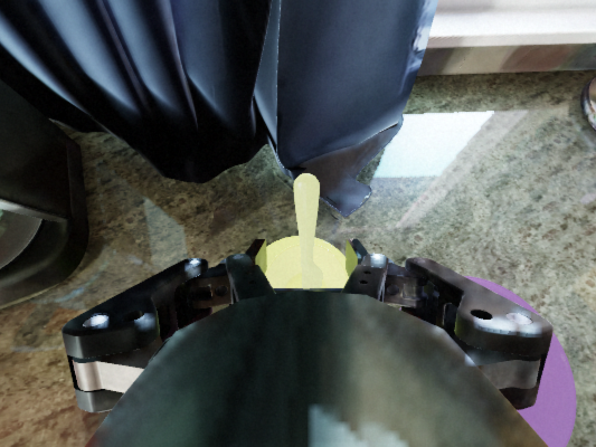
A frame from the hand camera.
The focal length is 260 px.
Along the camera's viewing axis, the yellow-green knife at x=302, y=186 is 21.2 centimeters out.
The estimated distance from the yellow-green knife at x=302, y=186 to pixel x=19, y=152 is 31.9 centimeters.
Pixel x=362, y=142 is at a depth of 38.9 centimeters.
Between pixel x=8, y=131 and pixel x=86, y=399, the greater distance from the camera belongs to pixel x=8, y=131.
